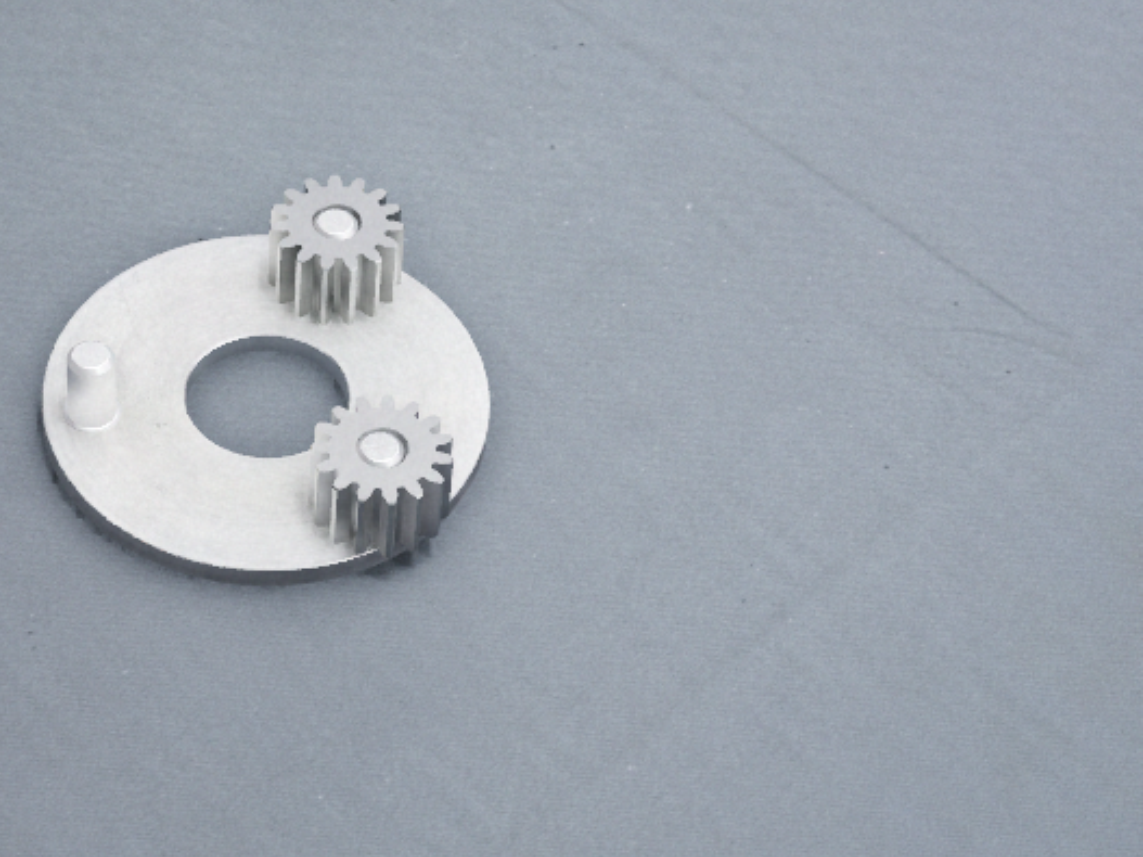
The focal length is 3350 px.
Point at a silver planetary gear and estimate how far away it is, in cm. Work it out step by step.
Pixel: (311, 285)
Endpoints: (333, 314), (339, 177)
Size in the image = √((339 − 333)² + (314 − 177)²) = 137 px
Actual size ≈ 4.3 cm
Distance = focal length × actual size / size in the image = 3350 × 4.3 / 137 = 105.1 cm
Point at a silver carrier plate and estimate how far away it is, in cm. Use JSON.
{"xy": [239, 523], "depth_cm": 99.3}
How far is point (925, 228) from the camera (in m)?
1.107
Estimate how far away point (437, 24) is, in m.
1.162
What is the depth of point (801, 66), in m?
1.158
